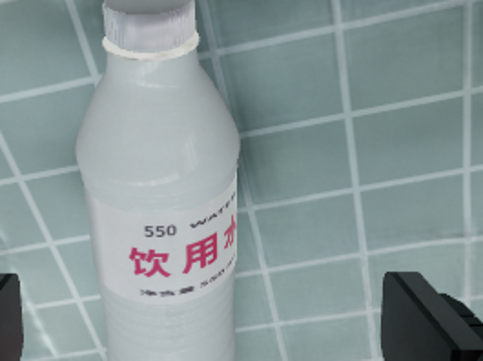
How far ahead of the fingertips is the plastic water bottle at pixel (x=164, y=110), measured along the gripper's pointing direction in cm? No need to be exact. 5
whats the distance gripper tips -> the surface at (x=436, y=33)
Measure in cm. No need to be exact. 15
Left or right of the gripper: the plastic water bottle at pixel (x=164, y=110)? left
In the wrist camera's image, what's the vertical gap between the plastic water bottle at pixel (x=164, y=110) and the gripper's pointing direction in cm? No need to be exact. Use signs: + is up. 4
